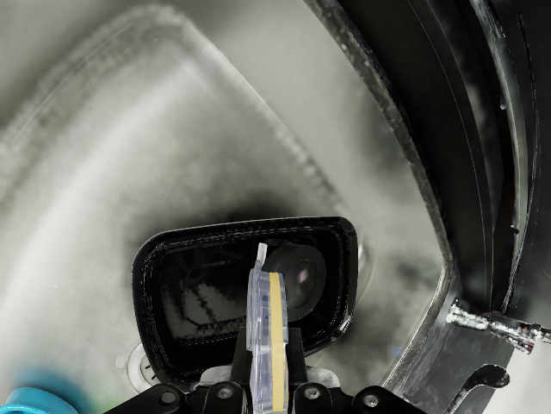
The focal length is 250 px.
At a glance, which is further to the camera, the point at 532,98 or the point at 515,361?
the point at 515,361

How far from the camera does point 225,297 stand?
0.786 ft

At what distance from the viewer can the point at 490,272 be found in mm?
168

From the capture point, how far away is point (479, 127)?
0.661ft

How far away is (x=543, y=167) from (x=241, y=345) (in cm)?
18.1

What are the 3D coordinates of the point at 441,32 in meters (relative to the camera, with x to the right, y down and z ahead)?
(0.069, -0.073, 0.071)

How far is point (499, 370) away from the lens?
0.14m

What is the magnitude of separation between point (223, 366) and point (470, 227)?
197 millimetres

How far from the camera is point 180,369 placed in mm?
183

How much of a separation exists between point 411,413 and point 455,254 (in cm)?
21.8

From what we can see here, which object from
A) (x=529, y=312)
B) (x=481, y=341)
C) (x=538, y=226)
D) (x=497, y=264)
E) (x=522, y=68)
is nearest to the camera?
(x=522, y=68)

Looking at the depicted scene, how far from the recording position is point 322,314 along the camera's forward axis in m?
0.28

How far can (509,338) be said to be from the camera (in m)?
0.16

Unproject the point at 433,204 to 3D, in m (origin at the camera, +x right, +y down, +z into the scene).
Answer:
(0.125, -0.002, 0.173)

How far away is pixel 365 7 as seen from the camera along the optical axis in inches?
3.55

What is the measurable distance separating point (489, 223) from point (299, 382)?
0.536 feet

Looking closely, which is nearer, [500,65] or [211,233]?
[500,65]
